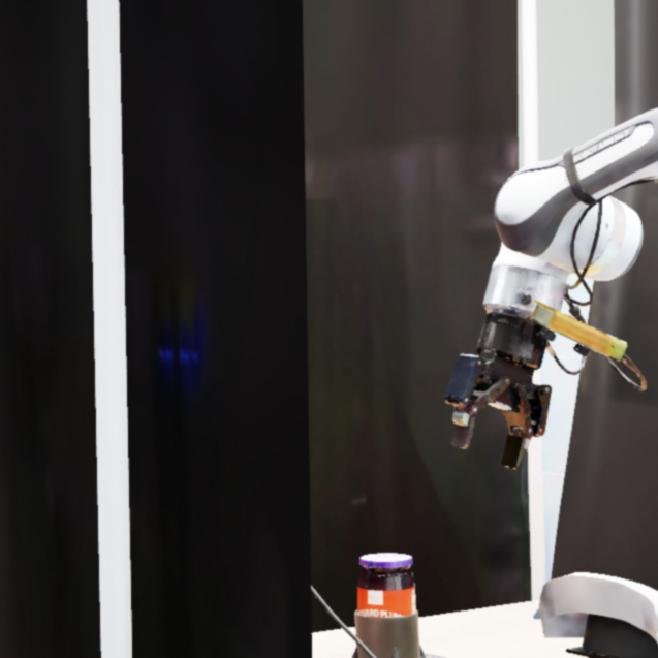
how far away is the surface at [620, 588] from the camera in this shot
3.23 m.

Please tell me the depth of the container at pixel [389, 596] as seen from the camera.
3.85 m.

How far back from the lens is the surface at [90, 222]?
3.14 m.

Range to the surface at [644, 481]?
4.46 m.

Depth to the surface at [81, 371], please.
3.17 m.

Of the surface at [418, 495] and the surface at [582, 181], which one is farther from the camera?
The surface at [418, 495].

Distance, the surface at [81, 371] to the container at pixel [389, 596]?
0.80 m.

